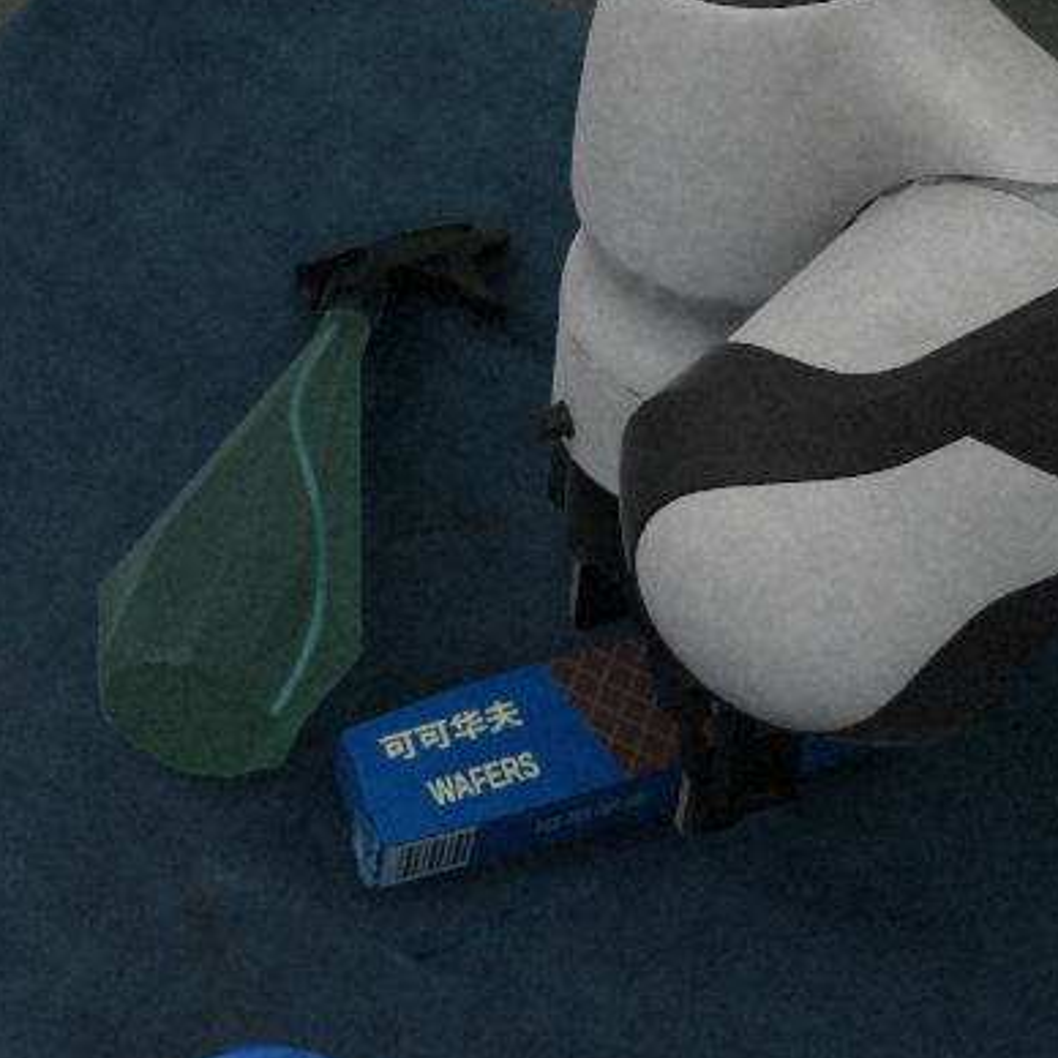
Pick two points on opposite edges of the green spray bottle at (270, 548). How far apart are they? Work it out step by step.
Real size ≈ 8.0 cm
Edge pixels: (190, 482), (362, 625)
Size in pixels = √((362 − 190)² + (625 − 482)²) = 224 px
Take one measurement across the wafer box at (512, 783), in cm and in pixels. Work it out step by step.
Real size ≈ 6.3 cm
Edge pixels: (485, 679), (530, 850)
Size in pixels = √((530 − 485)² + (850 − 679)²) = 177 px
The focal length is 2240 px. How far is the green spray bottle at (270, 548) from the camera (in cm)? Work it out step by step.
Distance = focal length × real size ÷ size in pixels = 2240 × 8.0 ÷ 224 = 80.0 cm
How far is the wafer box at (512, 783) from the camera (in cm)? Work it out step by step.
Distance = focal length × real size ÷ size in pixels = 2240 × 6.3 ÷ 177 = 79.7 cm
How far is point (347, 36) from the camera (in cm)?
101.0
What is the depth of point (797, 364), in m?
0.476
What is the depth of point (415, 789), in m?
0.761
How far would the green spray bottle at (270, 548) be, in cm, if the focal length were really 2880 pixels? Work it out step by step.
Distance = focal length × real size ÷ size in pixels = 2880 × 8.0 ÷ 224 = 102.9 cm
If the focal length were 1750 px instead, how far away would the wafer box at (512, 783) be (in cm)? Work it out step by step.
Distance = focal length × real size ÷ size in pixels = 1750 × 6.3 ÷ 177 = 62.3 cm
